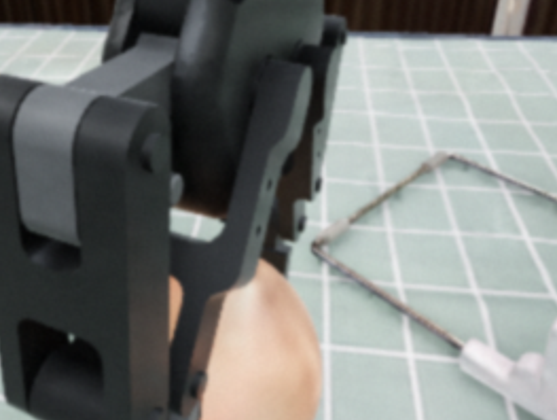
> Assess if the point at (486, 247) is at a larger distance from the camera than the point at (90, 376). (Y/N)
Y.
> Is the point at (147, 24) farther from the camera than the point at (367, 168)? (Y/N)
N.
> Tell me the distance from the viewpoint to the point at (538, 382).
11.1 in or so.
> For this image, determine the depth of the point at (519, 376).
11.2 in or so.
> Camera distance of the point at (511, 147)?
Maybe 18.2 in.
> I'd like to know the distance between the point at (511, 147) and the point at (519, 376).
Roughly 8.7 in in a straight line.
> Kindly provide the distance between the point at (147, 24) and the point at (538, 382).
Looks like 9.7 in.
